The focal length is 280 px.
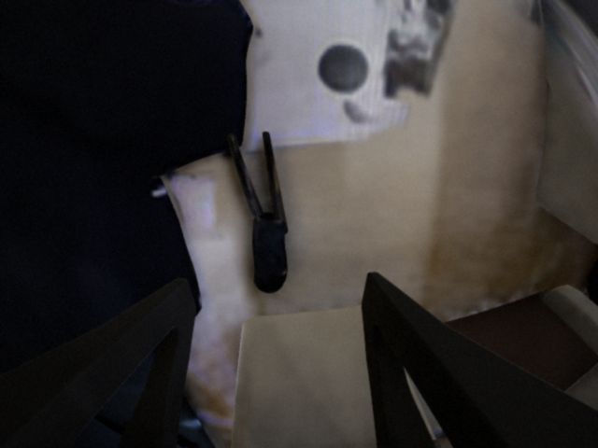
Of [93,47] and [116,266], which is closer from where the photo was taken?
[93,47]

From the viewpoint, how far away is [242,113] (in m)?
0.113

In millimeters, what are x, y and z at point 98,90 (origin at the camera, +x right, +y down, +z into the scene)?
(-86, -58, 91)

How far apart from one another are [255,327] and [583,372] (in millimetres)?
225

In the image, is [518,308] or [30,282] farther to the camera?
[518,308]

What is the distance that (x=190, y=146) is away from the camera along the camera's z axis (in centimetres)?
11.5

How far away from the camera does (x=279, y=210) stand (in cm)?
12.6

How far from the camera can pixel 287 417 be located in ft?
0.311

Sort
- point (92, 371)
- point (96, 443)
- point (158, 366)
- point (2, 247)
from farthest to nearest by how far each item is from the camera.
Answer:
point (96, 443)
point (2, 247)
point (158, 366)
point (92, 371)

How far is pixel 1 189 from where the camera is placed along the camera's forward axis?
0.088 m

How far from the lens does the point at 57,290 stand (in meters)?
0.107

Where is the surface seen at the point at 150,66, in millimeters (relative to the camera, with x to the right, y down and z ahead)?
(-61, -64, 93)

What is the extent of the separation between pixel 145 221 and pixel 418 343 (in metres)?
0.126

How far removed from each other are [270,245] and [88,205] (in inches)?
3.59

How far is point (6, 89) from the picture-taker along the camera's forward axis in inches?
3.04

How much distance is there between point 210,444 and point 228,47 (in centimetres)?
32.2

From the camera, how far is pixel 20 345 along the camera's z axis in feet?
0.359
